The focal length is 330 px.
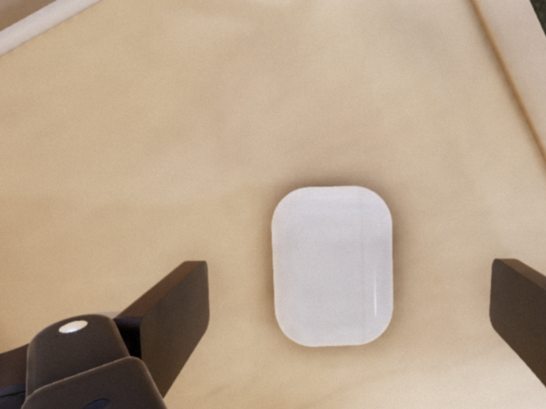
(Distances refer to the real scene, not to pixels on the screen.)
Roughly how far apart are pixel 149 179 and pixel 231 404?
102 mm

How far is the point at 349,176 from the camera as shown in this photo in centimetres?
13.1

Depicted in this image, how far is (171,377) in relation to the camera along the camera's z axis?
0.09 meters

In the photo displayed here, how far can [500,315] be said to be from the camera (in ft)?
0.29

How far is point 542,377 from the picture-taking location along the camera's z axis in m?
0.07

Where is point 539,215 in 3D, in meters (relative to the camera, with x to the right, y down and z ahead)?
(0.111, 0.005, 0.122)

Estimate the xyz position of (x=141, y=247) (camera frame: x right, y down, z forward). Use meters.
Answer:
(-0.052, 0.017, 0.148)

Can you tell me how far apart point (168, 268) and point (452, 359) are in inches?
4.96

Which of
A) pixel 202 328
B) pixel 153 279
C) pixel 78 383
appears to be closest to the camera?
pixel 78 383

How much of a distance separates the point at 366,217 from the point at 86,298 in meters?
0.12

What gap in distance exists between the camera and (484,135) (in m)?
0.12

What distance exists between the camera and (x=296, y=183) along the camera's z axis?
0.14 meters

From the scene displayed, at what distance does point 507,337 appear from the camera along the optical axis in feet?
0.28

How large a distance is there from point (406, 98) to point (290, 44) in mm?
50

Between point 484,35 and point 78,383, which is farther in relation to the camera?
point 484,35

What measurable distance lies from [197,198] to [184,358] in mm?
65

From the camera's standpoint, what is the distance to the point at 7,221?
154 mm

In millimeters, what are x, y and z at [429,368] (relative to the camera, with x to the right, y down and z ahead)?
(68, 71, 138)

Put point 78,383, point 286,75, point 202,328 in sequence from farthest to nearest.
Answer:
point 286,75, point 202,328, point 78,383

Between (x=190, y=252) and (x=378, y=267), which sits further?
(x=190, y=252)

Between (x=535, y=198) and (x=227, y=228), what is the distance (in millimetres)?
127

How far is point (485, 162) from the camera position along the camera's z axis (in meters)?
0.12

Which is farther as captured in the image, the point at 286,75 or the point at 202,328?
the point at 286,75
